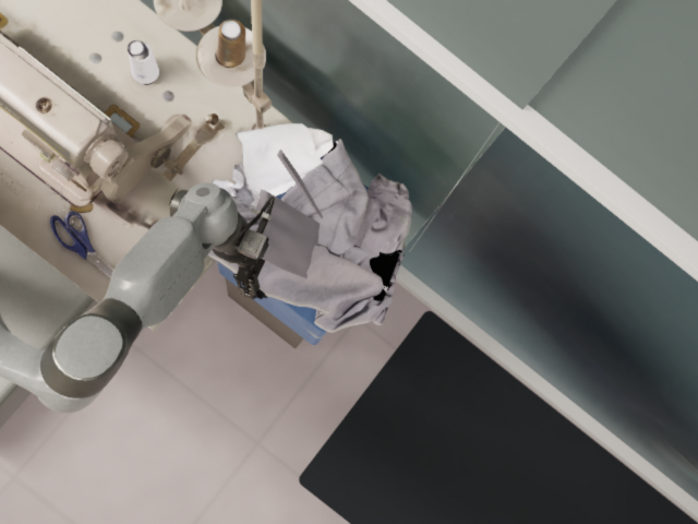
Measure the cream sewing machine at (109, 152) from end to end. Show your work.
Real size ≈ 6.7 cm
Opposite edges: (92, 170), (119, 143)
Size in pixels = √((119 − 92)² + (170 − 143)²) = 38 px
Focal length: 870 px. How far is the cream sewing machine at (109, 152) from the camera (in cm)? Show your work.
Distance from the camera = focal length × real size / size in pixels = 870 × 6.7 / 38 = 153.4 cm
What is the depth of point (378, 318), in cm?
176.5
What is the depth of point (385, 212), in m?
1.81
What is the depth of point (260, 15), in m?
1.30
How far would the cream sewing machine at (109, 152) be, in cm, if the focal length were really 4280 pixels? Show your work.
Distance from the camera = focal length × real size / size in pixels = 4280 × 6.7 / 38 = 754.6 cm
